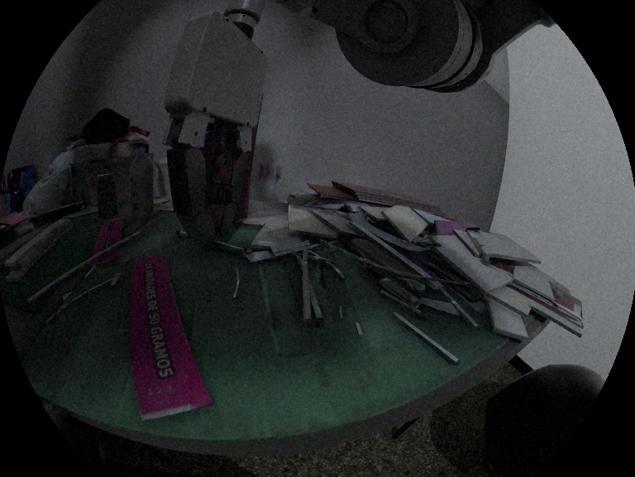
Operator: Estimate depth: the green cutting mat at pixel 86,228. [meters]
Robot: It's roughly 0.249 m from the lens.
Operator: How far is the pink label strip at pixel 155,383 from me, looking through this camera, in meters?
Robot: Its depth is about 0.086 m.
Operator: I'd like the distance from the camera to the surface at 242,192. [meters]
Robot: Roughly 0.393 m.
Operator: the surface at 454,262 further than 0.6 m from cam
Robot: no
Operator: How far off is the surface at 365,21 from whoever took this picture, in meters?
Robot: I'd estimate 0.084 m.
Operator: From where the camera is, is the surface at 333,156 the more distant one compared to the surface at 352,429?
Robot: yes
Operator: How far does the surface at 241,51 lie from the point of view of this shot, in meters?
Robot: That's 0.198 m.
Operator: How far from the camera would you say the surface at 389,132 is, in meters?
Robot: The surface at 389,132 sits about 0.785 m away.
